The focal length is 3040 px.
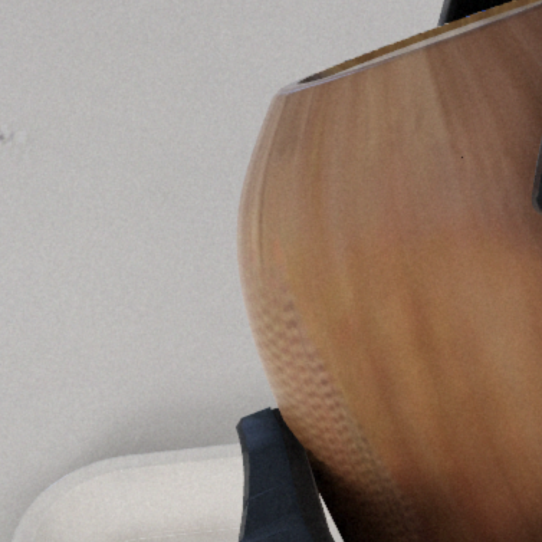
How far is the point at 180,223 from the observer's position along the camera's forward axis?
82.0 centimetres

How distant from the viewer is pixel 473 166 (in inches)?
14.42

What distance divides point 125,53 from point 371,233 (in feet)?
1.667

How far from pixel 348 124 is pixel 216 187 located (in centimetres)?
45.3

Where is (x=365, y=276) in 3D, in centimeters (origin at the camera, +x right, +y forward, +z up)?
(1.2, 37.1, -0.1)

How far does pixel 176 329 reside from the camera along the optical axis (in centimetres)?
79.2

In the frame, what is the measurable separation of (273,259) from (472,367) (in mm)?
32

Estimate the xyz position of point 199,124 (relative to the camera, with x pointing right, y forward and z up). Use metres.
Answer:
(-0.020, 0.848, 0.041)

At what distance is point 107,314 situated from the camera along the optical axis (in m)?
0.799

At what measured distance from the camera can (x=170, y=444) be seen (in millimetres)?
763

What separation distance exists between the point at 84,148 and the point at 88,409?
0.325ft

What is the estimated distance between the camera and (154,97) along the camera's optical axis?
0.858 m

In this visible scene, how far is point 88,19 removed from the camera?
0.885 metres

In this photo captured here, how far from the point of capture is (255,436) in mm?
399

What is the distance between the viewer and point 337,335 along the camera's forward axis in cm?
37.6

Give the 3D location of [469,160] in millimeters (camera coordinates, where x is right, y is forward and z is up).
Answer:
(24, 367, 13)

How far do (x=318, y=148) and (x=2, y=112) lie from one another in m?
0.489
